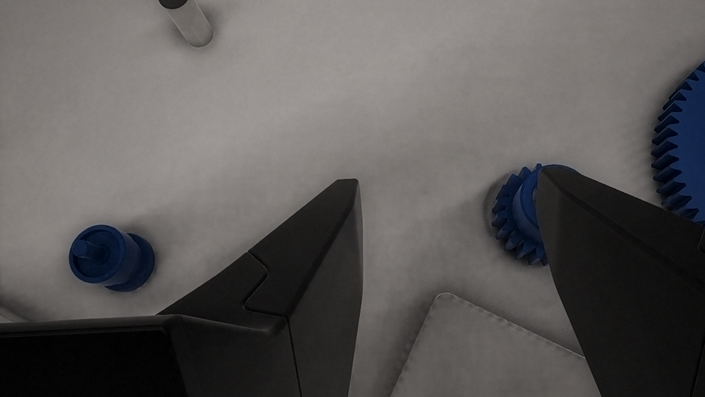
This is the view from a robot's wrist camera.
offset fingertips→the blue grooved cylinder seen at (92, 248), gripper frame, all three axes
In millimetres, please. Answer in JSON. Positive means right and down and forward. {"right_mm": -74, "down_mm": 17, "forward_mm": 8}
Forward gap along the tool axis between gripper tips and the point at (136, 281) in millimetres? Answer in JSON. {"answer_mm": 17}
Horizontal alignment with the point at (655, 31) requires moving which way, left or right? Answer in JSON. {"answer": "right"}
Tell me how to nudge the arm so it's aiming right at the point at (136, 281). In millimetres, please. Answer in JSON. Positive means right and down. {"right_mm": -71, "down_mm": 32}
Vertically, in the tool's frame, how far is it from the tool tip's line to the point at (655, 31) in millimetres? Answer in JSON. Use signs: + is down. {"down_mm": -18}
